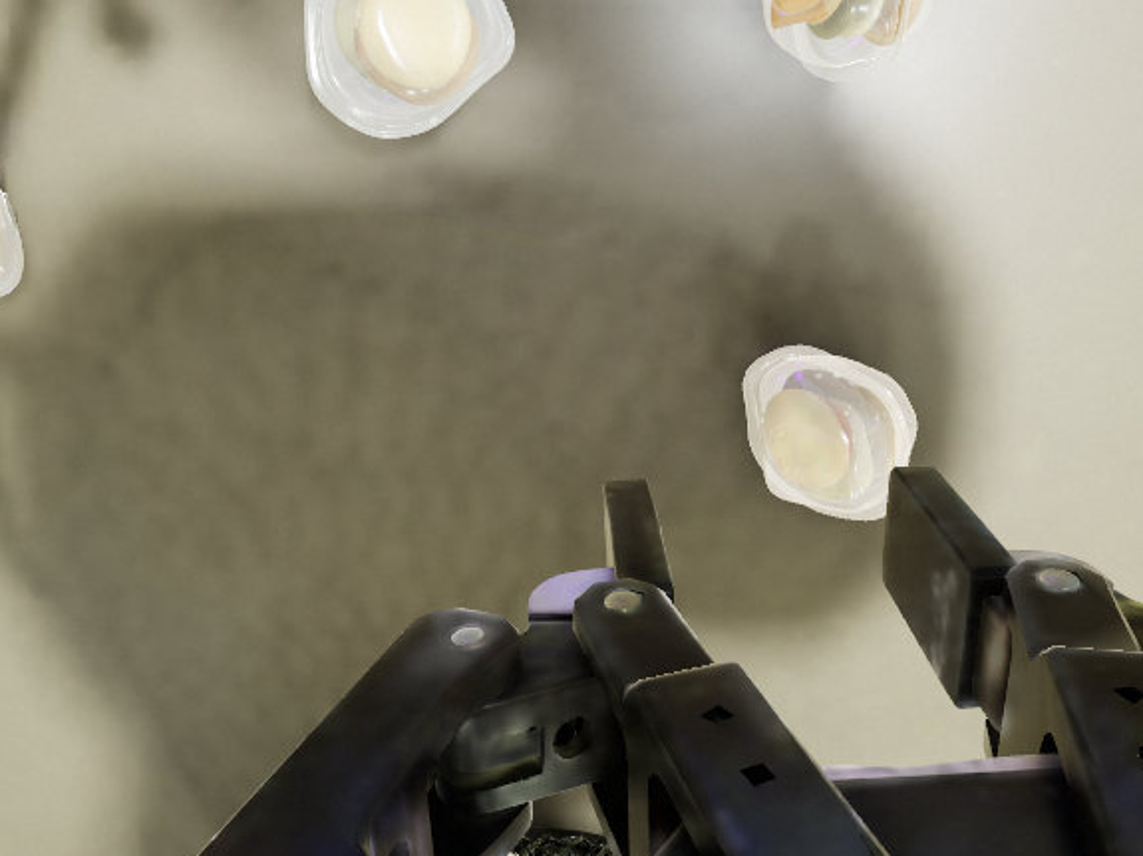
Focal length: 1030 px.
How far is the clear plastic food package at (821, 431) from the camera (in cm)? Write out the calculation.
Real size ≈ 4.1 cm
Edges: (745, 406), (908, 460)
Size in the image = √((908 - 745)² + (460 - 406)²) = 172 px
Depth = focal length × real size / size in the image = 1030 × 4.1 / 172 = 24.6 cm
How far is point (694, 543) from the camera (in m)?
0.282
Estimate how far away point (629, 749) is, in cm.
10.6
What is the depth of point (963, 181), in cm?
25.3
